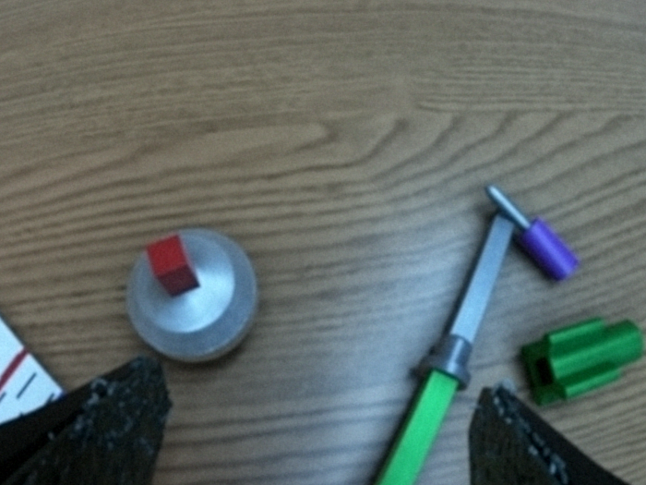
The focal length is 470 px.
Operator: Teleop question: on the wrist feed, do I drive up or down to aim at the white rectangular card seen at (x=20, y=395)?
Robot: down
Operator: Should the hand be moved left or right to match up with the green finned cylinder?
Robot: right
Operator: Side offset from my fingertips to the white rectangular card seen at (x=20, y=395) (cm)? Use signs: + is right.
Robot: -12.2
Operator: If the jaws kept going straight ahead, would they pass within 2 centimetres of the silver stepped disc?
Robot: No
